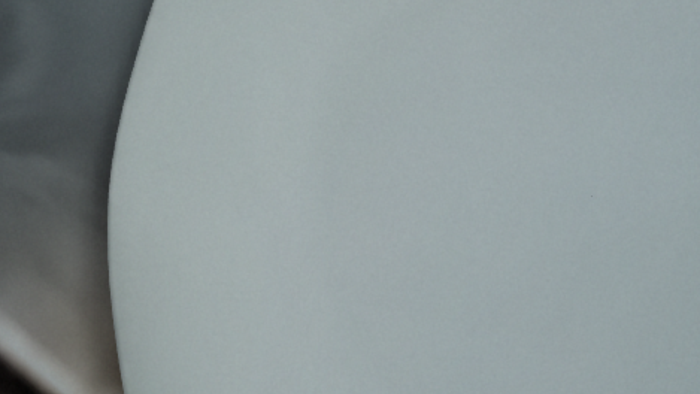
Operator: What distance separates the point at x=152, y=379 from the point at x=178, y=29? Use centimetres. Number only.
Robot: 7.0
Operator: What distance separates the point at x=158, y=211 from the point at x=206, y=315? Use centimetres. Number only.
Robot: 2.2
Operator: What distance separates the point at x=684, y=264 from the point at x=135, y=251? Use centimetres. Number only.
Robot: 10.4
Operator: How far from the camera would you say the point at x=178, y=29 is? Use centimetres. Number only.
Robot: 17.1
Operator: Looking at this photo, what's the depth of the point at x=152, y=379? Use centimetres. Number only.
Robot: 14.8
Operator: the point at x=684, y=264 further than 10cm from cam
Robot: Yes.
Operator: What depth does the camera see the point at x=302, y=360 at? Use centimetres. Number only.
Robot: 15.9
